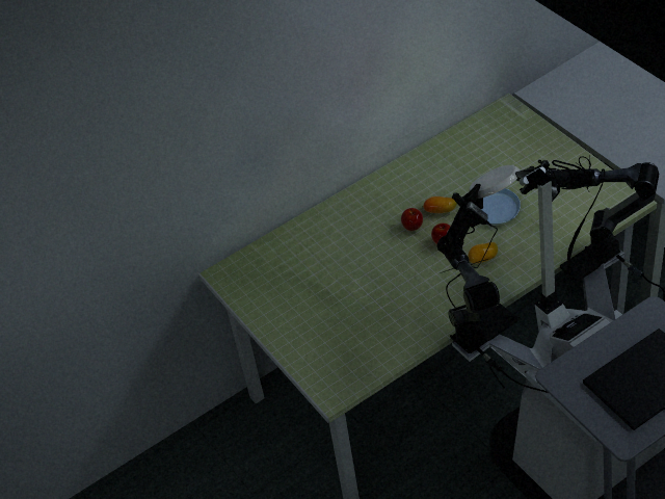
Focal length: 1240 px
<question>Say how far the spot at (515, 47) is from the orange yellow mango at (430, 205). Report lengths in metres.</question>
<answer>0.8 m</answer>
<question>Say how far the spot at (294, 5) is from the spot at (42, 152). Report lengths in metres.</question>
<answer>0.9 m</answer>
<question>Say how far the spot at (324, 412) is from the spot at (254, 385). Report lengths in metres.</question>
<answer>0.9 m</answer>
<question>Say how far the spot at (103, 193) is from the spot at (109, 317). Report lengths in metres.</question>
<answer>0.5 m</answer>
